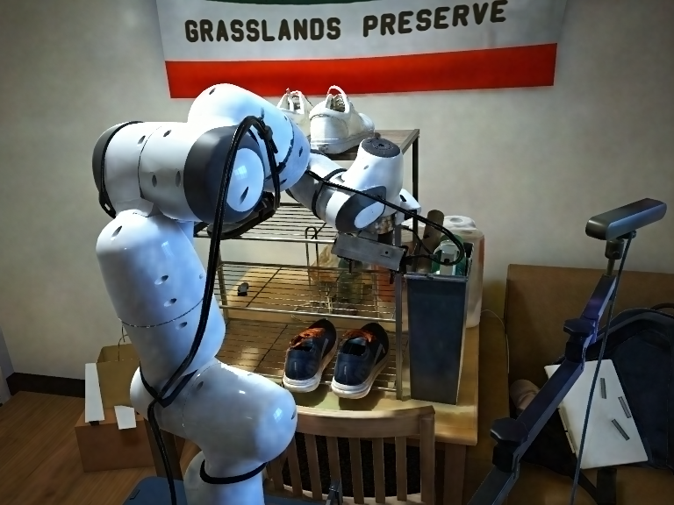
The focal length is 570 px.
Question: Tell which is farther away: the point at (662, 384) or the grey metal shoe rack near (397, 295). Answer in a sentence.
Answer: The point at (662, 384) is the farther one.

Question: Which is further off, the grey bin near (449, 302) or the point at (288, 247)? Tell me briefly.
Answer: Farther: the point at (288, 247)

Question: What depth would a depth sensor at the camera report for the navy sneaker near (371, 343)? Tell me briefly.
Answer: Estimated at 1.46 m.

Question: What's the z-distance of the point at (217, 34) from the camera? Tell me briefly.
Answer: Roughly 1.96 m from the viewpoint.

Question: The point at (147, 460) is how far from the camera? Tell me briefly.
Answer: Roughly 2.31 m.

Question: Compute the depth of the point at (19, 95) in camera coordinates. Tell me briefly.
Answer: Somewhere near 2.24 m.

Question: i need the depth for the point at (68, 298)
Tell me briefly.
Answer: Roughly 2.57 m from the viewpoint.

